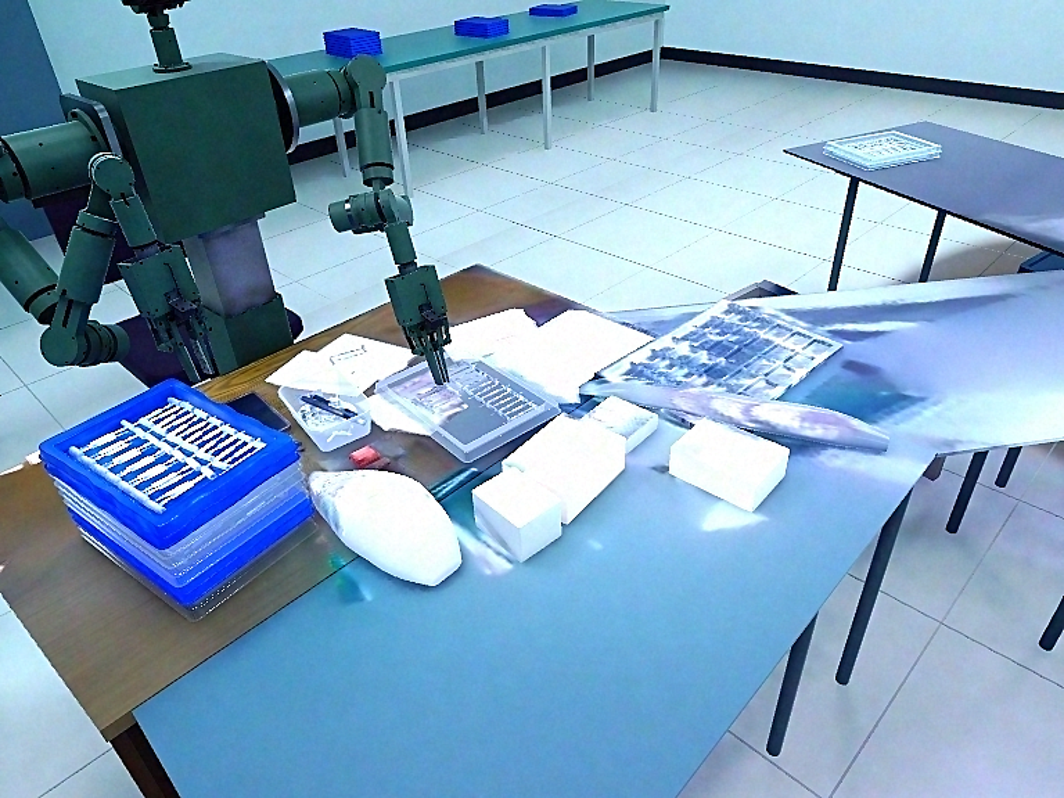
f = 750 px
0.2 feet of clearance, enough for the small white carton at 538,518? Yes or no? No.
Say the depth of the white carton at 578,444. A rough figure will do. I'd say 4 feet.
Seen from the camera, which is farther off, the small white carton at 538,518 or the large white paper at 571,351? That would be the large white paper.
